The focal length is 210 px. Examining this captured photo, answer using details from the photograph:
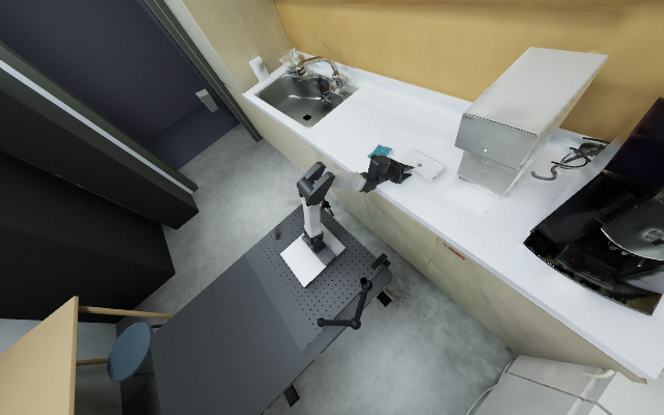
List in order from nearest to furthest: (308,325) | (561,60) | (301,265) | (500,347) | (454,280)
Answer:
(561,60) < (308,325) < (301,265) < (454,280) < (500,347)

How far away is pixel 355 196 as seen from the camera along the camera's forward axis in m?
1.431

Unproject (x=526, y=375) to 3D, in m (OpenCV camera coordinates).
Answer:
(0.866, 0.746, 0.949)

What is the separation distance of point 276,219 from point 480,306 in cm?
175.3

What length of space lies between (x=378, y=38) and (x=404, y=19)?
205 millimetres

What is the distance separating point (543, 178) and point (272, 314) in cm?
122.9

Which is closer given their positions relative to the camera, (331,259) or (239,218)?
(331,259)

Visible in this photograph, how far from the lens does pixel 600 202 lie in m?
0.491

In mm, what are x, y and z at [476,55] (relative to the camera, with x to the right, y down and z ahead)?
(600, -630, 883)

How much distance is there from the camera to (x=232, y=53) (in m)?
1.675

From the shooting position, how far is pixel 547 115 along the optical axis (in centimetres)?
49.8

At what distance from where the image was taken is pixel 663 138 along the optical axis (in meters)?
0.470

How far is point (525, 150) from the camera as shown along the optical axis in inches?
20.80

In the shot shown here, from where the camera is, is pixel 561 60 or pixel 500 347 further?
pixel 500 347

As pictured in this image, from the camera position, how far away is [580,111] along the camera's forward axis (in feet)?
2.493

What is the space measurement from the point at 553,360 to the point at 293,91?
2.392 meters

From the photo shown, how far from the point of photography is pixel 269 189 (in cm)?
241.7
